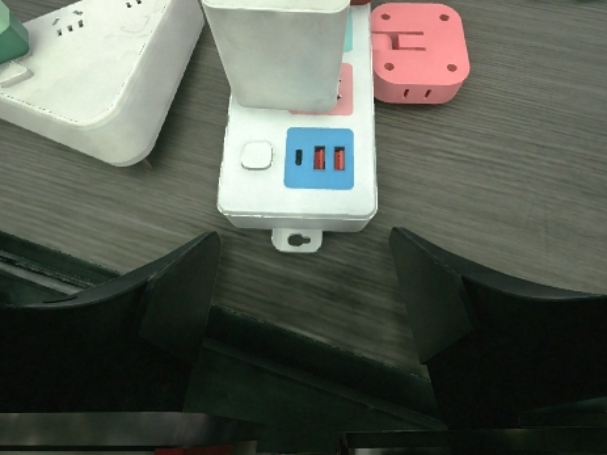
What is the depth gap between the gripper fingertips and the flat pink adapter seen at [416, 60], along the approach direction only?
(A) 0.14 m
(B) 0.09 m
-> (B) 0.09 m
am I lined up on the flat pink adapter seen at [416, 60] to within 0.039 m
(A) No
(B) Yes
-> (A) No
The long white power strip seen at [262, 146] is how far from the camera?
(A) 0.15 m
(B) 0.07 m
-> (A) 0.15 m
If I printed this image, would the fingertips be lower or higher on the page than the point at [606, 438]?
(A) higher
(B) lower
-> (A) higher
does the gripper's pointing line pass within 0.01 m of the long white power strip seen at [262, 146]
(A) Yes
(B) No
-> (B) No
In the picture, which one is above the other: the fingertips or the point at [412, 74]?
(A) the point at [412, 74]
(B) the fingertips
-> (A) the point at [412, 74]
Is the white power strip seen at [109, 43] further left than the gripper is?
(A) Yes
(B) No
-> (A) Yes
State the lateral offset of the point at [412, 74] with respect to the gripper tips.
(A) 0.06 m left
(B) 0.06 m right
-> (B) 0.06 m right
